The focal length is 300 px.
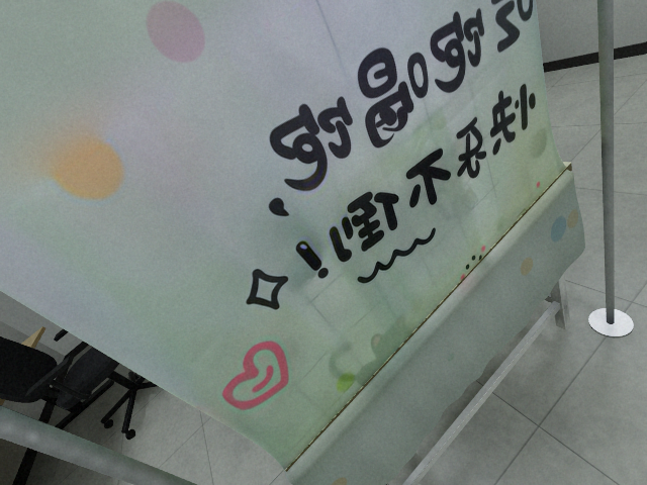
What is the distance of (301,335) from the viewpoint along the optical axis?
516 millimetres

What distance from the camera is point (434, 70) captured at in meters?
0.490

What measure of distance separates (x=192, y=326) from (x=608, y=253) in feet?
3.806

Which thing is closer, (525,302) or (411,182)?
(411,182)

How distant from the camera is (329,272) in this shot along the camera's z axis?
1.647 feet

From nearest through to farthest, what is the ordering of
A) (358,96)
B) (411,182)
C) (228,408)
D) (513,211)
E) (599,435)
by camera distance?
(358,96), (228,408), (411,182), (513,211), (599,435)

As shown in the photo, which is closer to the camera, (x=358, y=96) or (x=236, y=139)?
(x=236, y=139)

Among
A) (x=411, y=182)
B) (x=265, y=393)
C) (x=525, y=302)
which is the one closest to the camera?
(x=265, y=393)

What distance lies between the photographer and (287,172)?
0.412 meters

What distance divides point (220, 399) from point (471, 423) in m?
1.059

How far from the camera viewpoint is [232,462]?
4.956 ft

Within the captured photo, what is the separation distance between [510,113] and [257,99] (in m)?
0.540

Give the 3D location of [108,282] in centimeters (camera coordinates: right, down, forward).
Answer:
(-24.4, 4.5, 34.3)

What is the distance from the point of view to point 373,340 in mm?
608

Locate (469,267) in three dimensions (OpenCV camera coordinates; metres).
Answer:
(0.338, 0.057, 0.698)

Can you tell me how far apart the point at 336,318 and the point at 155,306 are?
0.293 meters

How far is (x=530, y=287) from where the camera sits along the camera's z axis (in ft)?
2.682

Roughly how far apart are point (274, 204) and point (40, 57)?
0.262 meters

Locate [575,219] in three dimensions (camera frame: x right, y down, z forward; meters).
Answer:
(0.705, -0.064, 0.842)

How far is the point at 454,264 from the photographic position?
0.666m

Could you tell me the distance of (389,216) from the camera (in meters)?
0.541

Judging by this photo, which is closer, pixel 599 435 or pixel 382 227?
pixel 382 227

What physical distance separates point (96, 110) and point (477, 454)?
1.374 meters
